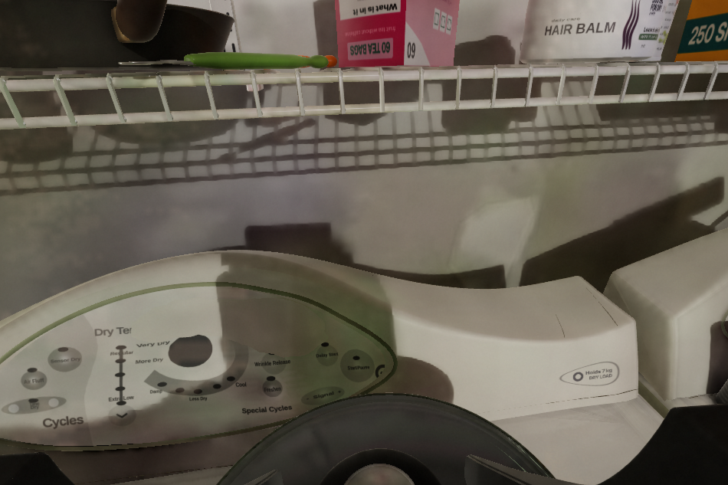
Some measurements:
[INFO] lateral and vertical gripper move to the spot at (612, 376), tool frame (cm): 25 to the right, 11 down
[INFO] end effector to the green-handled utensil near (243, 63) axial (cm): 16
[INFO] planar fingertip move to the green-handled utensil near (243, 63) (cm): 8 to the left, 17 up
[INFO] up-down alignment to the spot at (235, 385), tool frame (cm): 8 down
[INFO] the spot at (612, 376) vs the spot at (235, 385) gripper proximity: spot at (235, 385)
